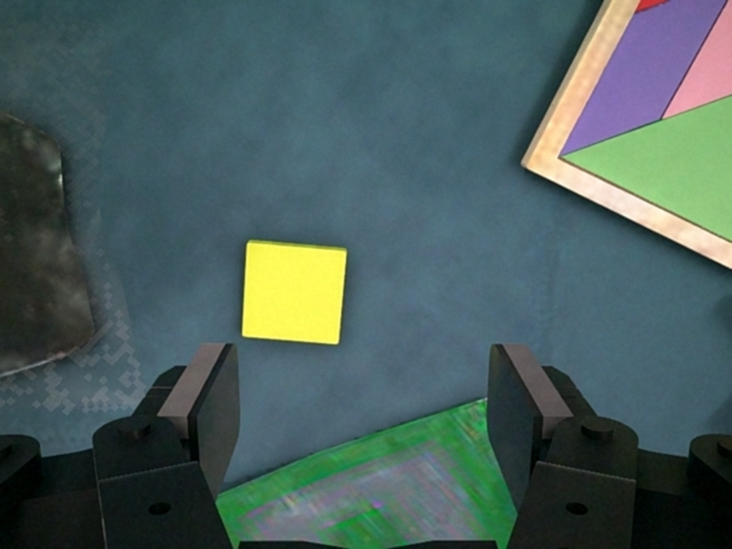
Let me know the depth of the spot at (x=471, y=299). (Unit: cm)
26.8cm
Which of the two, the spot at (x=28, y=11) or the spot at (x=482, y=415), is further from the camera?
the spot at (x=482, y=415)
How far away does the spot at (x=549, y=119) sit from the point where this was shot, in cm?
24.3cm
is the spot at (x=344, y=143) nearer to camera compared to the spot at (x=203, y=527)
no
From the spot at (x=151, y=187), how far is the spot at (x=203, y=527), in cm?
19.5cm
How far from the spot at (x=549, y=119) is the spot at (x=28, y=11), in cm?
17.7cm
